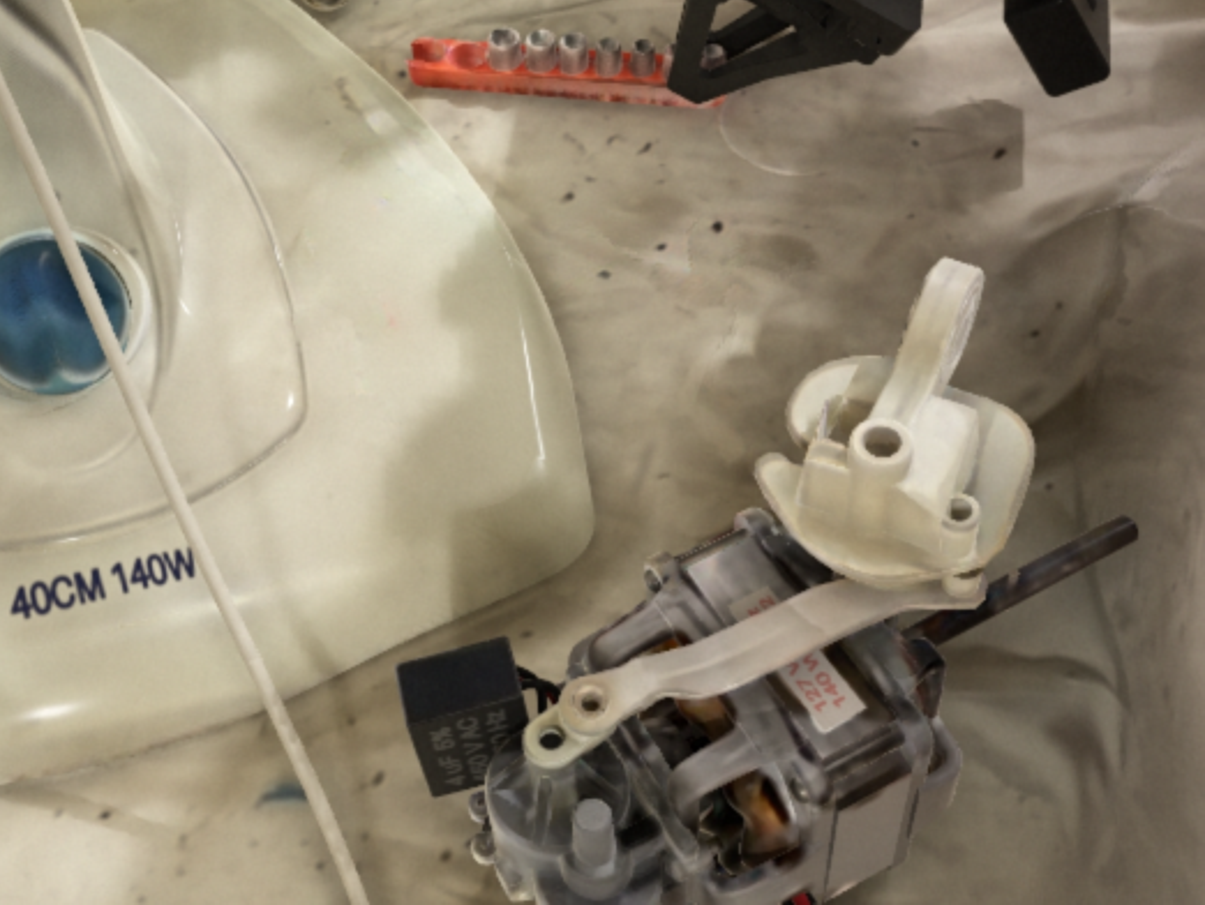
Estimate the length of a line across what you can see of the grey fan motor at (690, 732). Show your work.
Actual size ≈ 16.2 cm
Edge pixels: (497, 877), (1029, 481)
Size in pixels = √((1029 − 497)² + (877 − 481)²) = 663 px
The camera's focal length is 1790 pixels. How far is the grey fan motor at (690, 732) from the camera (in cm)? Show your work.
Depth = focal length × actual size / size in pixels = 1790 × 16.2 / 663 = 43.7 cm
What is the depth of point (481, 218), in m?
0.60
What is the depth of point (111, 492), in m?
0.54
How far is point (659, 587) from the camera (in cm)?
45.6
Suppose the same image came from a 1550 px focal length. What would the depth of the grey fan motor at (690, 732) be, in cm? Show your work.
Depth = focal length × actual size / size in pixels = 1550 × 16.2 / 663 = 37.9 cm
